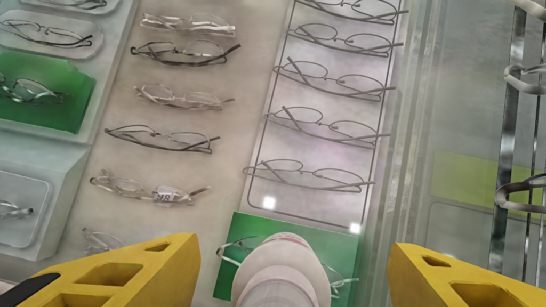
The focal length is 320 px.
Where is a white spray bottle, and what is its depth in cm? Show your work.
Pixel: (274, 254)
Edge pixels: (237, 269), (324, 269)
Apparent size = 324 − 237 = 87 px
Physical size ≈ 2.4 cm
Distance = focal length × physical size / apparent size = 320 × 2.4 / 87 = 8.8 cm
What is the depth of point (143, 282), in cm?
6.6
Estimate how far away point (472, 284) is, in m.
0.068
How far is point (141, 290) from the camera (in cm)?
6.4
